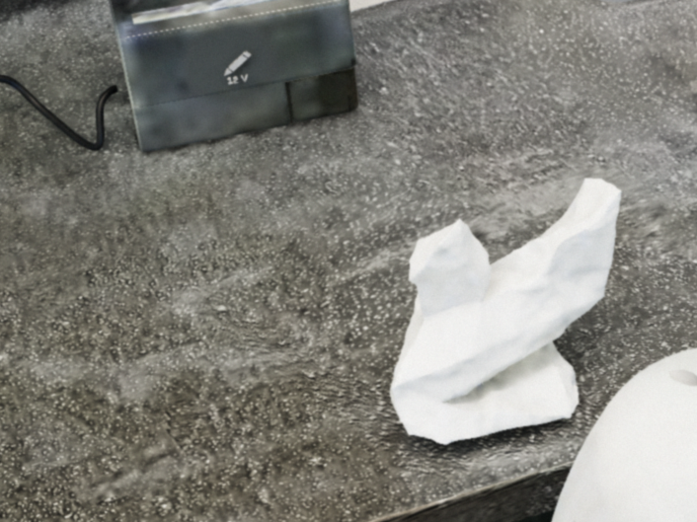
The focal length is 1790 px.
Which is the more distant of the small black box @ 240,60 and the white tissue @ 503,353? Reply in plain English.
Of the pair the small black box @ 240,60 and the white tissue @ 503,353, the one farther out is the small black box.
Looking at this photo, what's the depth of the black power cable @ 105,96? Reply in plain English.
The photo places the black power cable @ 105,96 at a depth of 1238 mm.
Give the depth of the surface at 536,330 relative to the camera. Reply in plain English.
From the viewpoint of this photo, the surface at 536,330 is 998 mm away.
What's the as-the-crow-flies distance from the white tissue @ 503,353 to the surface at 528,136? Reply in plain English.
The white tissue @ 503,353 and the surface at 528,136 sit about 267 mm from each other.
